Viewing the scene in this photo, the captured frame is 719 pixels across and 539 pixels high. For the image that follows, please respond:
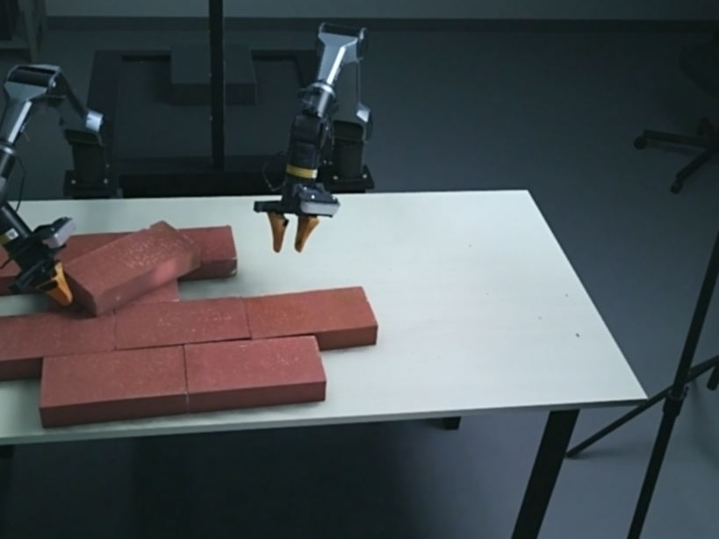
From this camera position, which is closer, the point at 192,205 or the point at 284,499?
the point at 192,205

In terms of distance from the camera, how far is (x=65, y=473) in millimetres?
2280

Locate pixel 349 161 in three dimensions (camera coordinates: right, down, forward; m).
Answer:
(-0.023, -0.254, 2.037)

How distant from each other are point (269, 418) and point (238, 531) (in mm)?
813

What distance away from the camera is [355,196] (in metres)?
2.068

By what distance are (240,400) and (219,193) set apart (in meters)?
1.133

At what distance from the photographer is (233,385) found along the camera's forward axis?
1479 millimetres

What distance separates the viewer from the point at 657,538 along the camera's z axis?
89.96 inches

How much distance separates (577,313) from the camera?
1.789 metres

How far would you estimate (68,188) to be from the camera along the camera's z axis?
1.955 metres

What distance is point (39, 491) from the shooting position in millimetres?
2230

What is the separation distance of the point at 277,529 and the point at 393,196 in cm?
88.4

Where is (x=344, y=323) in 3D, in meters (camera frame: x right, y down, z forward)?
(-0.028, 0.100, 1.628)

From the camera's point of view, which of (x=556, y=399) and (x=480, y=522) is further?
(x=480, y=522)

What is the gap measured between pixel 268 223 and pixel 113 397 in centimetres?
63.6

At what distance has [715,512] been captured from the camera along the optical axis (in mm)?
2368

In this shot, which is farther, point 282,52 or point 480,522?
point 282,52
